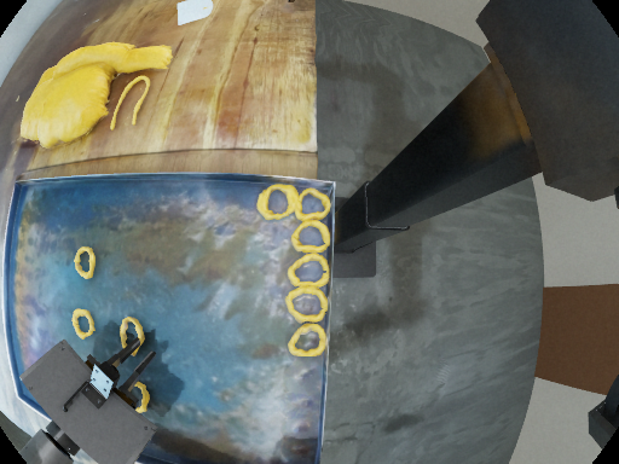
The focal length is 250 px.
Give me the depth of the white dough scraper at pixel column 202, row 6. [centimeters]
44.0 centimetres.
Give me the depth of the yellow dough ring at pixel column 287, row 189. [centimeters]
37.7 centimetres.
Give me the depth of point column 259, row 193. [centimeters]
37.6 centimetres.
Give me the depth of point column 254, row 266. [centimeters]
35.8 centimetres.
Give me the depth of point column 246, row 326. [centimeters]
34.2 centimetres.
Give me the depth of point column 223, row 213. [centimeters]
36.4 centimetres.
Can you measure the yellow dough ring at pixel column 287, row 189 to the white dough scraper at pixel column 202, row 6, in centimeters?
60.2 centimetres.
